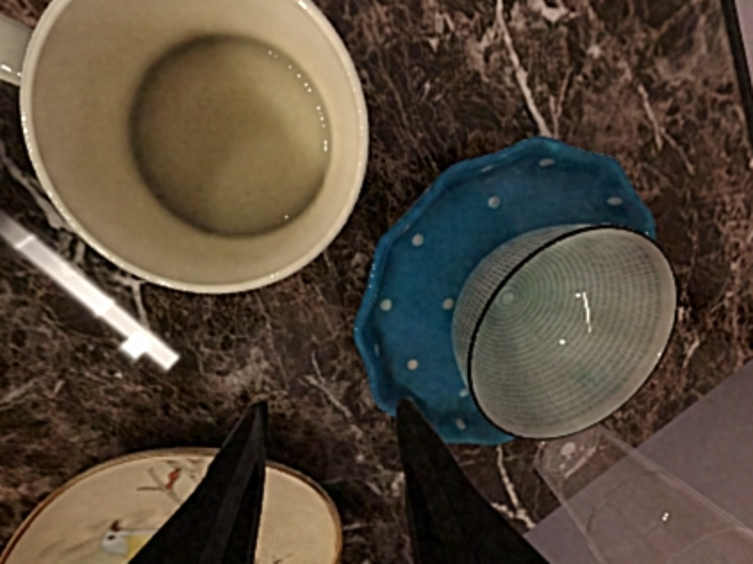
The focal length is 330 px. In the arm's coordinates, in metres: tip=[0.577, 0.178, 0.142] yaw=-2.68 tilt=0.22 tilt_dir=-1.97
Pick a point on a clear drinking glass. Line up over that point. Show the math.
Clear drinking glass: at (609, 484)
Going straight down, the gripper lands at: (296, 280)
Gap right in the image ≈ 0.202 m
Gap up in the image ≈ -0.140 m
Image right, in the arm's axes = (cos(yaw), sin(yaw)) = (cos(-2.68), sin(-2.68)) = (-0.895, -0.445)
Image up, in the arm's axes = (-sin(yaw), cos(yaw)) = (0.445, -0.895)
Move = gap right × image right + gap up × image up = 0.202 × (-0.895, -0.445) + (-0.140) × (0.445, -0.895) = (-0.243, 0.035) m
Goal = tip + move = (0.577, 0.178) + (-0.243, 0.035) = (0.334, 0.213) m
Length of the move = √((-0.243)² + 0.035²) = 0.246 m
Lined up to begin with (within 0.02 m)? 0.246 ≥ 0.02, so no
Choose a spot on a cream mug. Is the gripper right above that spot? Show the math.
Cream mug: at (138, 81)
Going straight down, the gripper lands at: (296, 280)
Gap right in the image ≈ -0.068 m
Gap up in the image ≈ 0.104 m
Image right, in the arm's axes = (cos(yaw), sin(yaw)) = (cos(-2.68), sin(-2.68)) = (-0.895, -0.445)
Image up, in the arm's axes = (-sin(yaw), cos(yaw)) = (0.445, -0.895)
Move = gap right × image right + gap up × image up = -0.068 × (-0.895, -0.445) + 0.104 × (0.445, -0.895) = (0.107, -0.063) m
Goal = tip + move = (0.577, 0.178) + (0.107, -0.063) = (0.684, 0.115) m
Length of the move = √(0.107² + (-0.063)²) = 0.124 m
Lined up (within 0.02 m)? 0.124 ≥ 0.02, so no
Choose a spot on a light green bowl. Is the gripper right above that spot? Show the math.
Light green bowl: at (525, 364)
Going straight down, the gripper lands at: (296, 280)
Gap right in the image ≈ 0.132 m
Gap up in the image ≈ -0.048 m
Image right, in the arm's axes = (cos(yaw), sin(yaw)) = (cos(-2.68), sin(-2.68)) = (-0.895, -0.445)
Image up, in the arm's axes = (-sin(yaw), cos(yaw)) = (0.445, -0.895)
Move = gap right × image right + gap up × image up = 0.132 × (-0.895, -0.445) + (-0.048) × (0.445, -0.895) = (-0.140, -0.016) m
Goal = tip + move = (0.577, 0.178) + (-0.140, -0.016) = (0.437, 0.162) m
Length of the move = √((-0.140)² + (-0.016)²) = 0.141 m
Lined up (within 0.02 m)? 0.141 ≥ 0.02, so no
